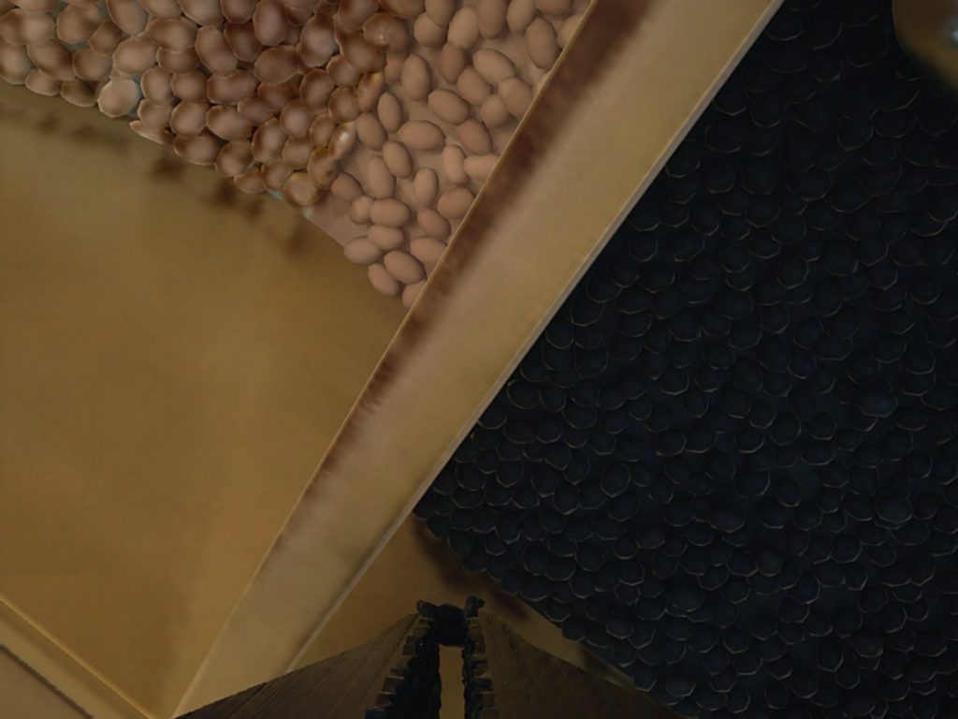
Input: For alignment with the black bean seen at (892, 506), would you move the gripper left or right? Use a full sentence.
Output: The black bean seen at (892, 506) is positioned to the gripper's right.
Input: Distance from the jaw tips to the black bean seen at (892, 506) along the approach axis? Roughly is fine. Use a full sentence.
Output: Measured along the approach axis, the fingertips are short of the black bean seen at (892, 506) by 9 cm.
